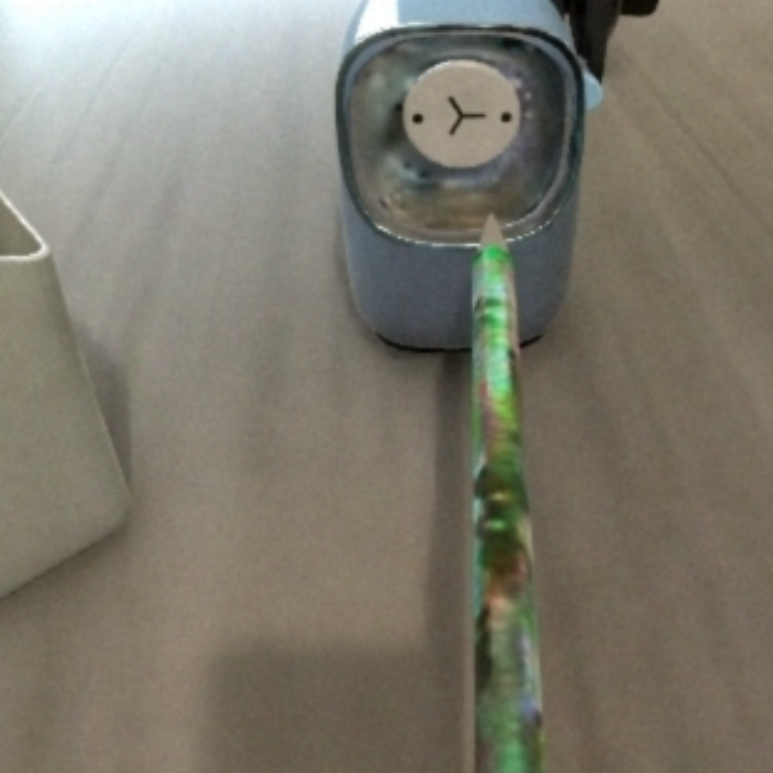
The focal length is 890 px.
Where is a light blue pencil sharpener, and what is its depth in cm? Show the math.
Pixel: (431, 137)
Edge pixels: (338, 164), (581, 164)
Size in the image = 581 - 338 = 243 px
True size ≈ 5.7 cm
Distance from the camera = focal length × true size / size in the image = 890 × 5.7 / 243 = 20.9 cm
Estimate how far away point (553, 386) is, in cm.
23.1
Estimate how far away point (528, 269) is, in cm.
21.5
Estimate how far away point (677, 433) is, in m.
0.218
